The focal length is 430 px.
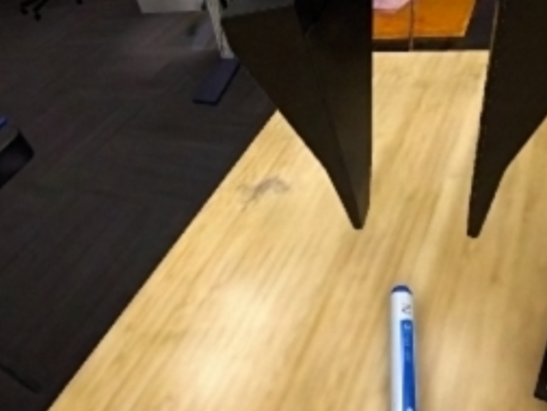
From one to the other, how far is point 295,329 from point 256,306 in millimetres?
26

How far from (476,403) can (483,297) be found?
0.174 ft

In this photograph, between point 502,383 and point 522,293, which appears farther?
point 522,293

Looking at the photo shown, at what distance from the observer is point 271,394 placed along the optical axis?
192 mm

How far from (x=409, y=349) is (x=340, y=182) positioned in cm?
9.5

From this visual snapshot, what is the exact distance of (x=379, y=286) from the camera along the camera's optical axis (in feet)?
0.740

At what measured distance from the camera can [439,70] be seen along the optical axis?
36.9 cm

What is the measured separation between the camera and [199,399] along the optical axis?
195mm

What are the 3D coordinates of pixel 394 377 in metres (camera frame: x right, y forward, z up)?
(0.050, 0.181, -0.073)

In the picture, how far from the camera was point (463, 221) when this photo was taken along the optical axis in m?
0.248

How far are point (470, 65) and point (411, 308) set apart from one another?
0.240 m

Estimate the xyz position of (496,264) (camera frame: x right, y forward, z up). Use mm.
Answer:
(110, 223, -31)

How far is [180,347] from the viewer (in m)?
0.218

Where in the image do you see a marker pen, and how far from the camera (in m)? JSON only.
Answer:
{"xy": [398, 396], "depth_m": 0.174}

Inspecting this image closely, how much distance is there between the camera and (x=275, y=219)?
0.277 meters

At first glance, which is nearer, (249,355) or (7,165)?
(249,355)

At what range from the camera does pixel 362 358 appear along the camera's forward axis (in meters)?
0.198

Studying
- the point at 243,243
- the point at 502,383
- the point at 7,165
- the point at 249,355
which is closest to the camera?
the point at 502,383
